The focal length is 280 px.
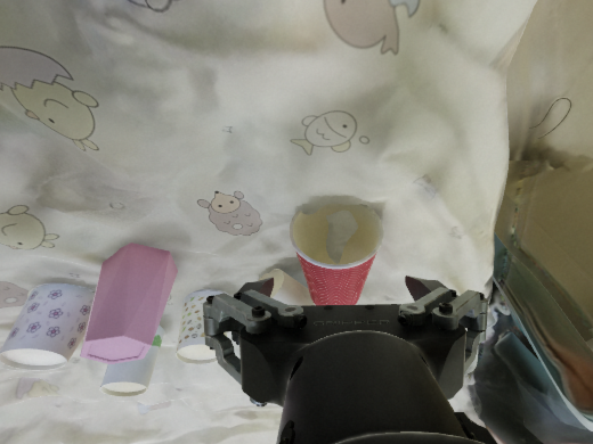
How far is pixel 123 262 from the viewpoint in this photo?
0.294m

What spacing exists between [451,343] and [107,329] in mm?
267

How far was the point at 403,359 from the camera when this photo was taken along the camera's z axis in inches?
2.82

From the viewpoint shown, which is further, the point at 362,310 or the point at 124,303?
the point at 124,303

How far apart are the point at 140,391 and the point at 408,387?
1.453 ft

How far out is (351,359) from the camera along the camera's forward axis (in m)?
0.071

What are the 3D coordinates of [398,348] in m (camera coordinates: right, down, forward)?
(0.030, 0.037, 0.077)

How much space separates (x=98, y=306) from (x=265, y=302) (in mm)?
212

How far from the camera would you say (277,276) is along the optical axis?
35.3 centimetres

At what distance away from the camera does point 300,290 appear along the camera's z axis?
34.3 centimetres

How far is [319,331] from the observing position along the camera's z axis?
4.36 inches

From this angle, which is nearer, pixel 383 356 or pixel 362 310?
pixel 383 356

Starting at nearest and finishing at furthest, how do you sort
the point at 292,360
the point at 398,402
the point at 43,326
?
1. the point at 398,402
2. the point at 292,360
3. the point at 43,326

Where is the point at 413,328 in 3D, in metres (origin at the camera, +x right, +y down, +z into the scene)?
(0.048, 0.044, 0.108)

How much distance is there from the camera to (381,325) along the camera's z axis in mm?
113

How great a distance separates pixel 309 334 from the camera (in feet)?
0.359

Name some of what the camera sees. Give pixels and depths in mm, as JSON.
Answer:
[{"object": "pale pink patterned paper cup", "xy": [41, 321], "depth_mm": 319}, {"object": "pink faceted plastic cup", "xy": [126, 299], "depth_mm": 269}, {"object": "red rippled paper cup", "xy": [363, 247], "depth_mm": 310}]

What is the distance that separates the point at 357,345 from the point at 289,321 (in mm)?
42
